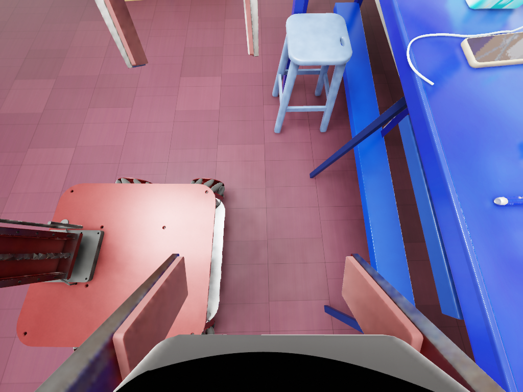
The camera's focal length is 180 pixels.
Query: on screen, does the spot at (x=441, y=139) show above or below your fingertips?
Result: above
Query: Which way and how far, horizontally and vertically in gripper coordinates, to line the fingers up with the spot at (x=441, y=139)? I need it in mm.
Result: 322 to the right, 88 up
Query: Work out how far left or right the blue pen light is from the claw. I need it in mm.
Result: 371 to the right
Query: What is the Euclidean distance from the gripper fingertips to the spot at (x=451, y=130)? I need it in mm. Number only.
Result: 447
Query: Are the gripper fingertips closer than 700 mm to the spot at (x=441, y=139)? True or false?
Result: true
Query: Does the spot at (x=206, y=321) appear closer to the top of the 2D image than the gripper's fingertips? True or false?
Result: false
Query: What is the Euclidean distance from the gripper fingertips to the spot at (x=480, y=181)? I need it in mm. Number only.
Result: 422
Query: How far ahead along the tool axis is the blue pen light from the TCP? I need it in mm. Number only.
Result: 188
